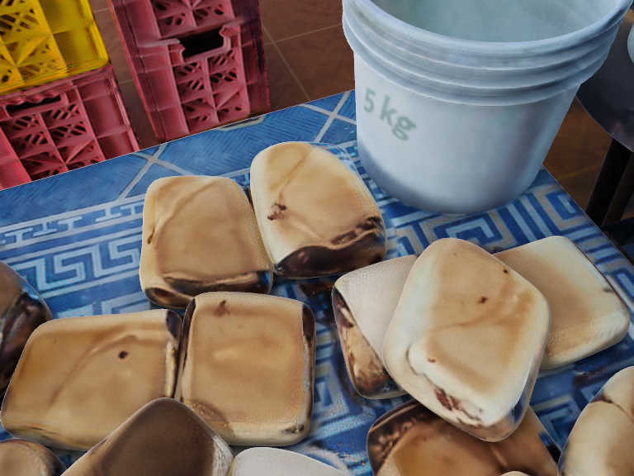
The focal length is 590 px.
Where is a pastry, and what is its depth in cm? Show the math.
Location: (231, 253)
Edge pixels: (142, 248), (259, 228)
Span in pixels = √((259 - 142)² + (248 - 228)²) = 119 px
Actual span ≈ 9.5 cm
Depth = focal length × actual span / span in pixels = 590 × 9.5 / 119 = 47.1 cm
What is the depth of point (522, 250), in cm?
46.0
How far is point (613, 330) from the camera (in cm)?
42.3
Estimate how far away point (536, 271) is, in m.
0.443
